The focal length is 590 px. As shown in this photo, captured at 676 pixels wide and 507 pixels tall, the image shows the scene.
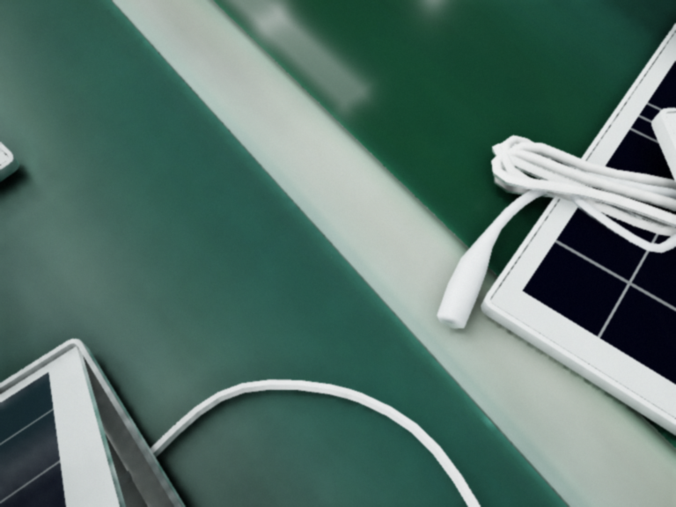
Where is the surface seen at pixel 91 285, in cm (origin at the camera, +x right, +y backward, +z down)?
(-9.0, -21.5, 1.2)

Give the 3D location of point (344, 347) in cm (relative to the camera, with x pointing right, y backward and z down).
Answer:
(0.2, -20.3, 3.2)

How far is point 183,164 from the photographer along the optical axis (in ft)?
0.796

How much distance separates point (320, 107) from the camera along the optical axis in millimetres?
256

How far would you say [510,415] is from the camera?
0.625 ft

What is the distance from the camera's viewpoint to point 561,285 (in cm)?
20.4

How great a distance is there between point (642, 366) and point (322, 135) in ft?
0.481

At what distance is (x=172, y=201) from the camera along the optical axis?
23.4cm

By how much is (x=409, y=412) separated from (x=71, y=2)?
0.834 feet

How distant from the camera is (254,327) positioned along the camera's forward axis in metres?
0.207

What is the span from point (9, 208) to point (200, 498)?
137 mm

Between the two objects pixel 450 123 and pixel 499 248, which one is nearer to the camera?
pixel 499 248

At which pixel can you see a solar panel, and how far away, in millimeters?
(623, 319), 197 millimeters

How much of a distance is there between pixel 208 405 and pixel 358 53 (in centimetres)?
17.3

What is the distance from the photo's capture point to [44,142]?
248 mm

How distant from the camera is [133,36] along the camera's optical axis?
0.919ft

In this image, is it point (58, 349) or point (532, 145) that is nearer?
point (58, 349)

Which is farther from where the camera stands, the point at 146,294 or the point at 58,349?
the point at 146,294
